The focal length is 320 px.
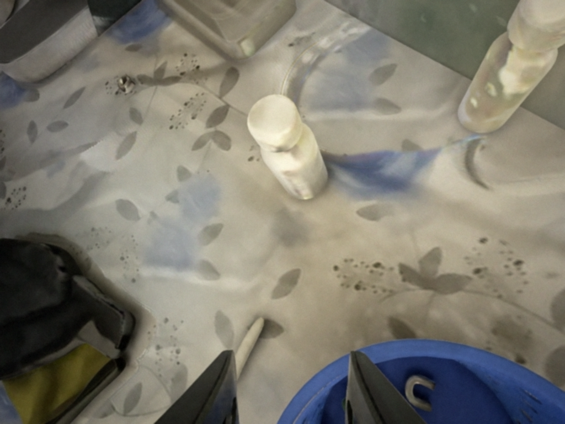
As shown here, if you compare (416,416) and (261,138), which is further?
(261,138)

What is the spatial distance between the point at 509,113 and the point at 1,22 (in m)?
0.63

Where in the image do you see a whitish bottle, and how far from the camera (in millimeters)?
[496,78], 199 millimeters

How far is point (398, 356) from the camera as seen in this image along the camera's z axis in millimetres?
143

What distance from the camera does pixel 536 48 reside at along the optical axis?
170 mm

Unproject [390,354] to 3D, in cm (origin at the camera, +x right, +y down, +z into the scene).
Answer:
(4.8, 6.3, 14.4)

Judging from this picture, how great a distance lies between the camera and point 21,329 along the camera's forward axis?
11.60 inches

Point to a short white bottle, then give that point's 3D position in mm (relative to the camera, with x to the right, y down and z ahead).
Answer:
[293,175], at (8, -25, 228)

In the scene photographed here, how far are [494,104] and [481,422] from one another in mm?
208

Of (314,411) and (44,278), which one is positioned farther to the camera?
(44,278)

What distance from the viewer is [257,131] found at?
0.19 m

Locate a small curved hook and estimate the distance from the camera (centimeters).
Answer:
(409, 387), 21.4 centimeters

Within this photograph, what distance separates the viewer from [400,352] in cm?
14.3

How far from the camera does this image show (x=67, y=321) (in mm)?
285

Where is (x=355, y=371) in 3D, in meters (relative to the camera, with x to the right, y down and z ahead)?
(0.018, 0.039, 0.080)

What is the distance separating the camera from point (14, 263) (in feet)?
0.99

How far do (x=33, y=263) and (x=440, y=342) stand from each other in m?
0.34

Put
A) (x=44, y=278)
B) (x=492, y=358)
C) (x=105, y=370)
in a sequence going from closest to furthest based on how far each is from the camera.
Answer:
(x=492, y=358)
(x=105, y=370)
(x=44, y=278)

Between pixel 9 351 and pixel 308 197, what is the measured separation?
0.30 meters

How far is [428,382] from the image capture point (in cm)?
21.2
